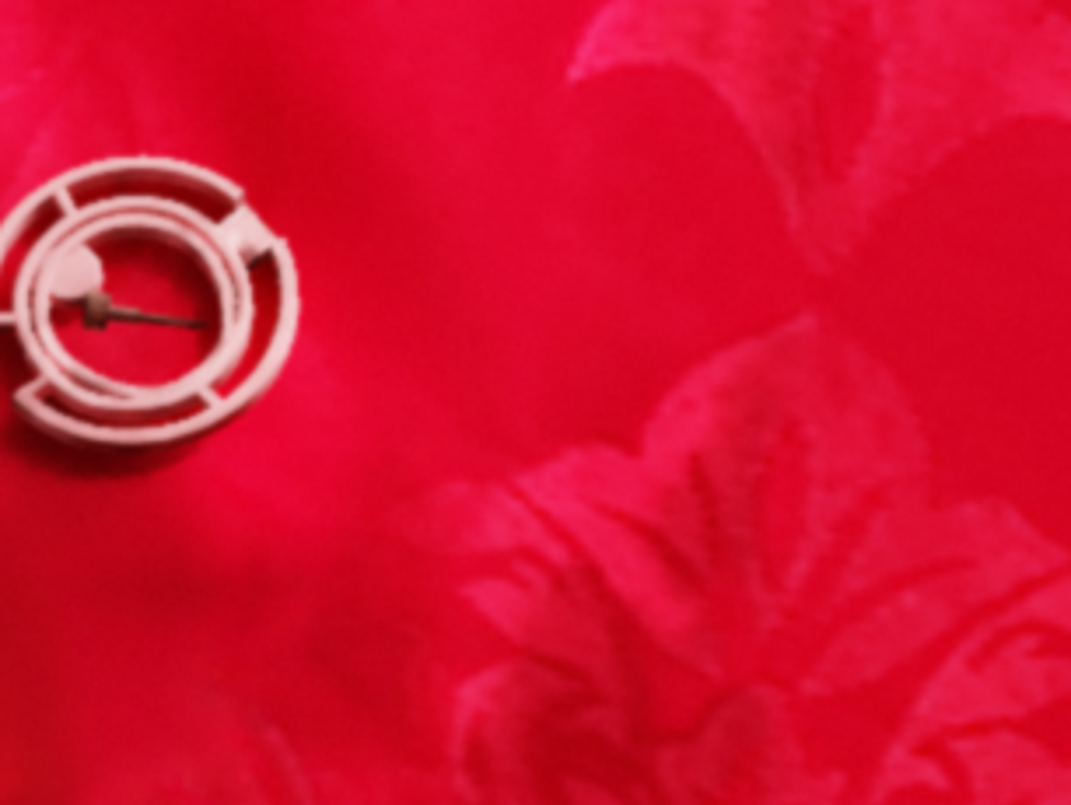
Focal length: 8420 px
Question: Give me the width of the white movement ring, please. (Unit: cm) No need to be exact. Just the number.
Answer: 3

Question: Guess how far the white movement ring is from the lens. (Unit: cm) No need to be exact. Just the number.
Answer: 80

